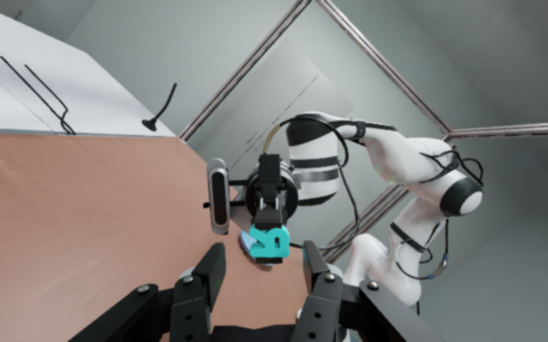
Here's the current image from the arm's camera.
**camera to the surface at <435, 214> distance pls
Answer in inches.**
Around 25 in

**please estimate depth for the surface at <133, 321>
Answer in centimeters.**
Around 9 cm

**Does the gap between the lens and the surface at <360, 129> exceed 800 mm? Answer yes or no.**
No

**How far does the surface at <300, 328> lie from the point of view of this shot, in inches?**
Around 3 in

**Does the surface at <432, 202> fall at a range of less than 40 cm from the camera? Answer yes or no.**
No

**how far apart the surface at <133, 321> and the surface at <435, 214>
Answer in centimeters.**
Around 75 cm

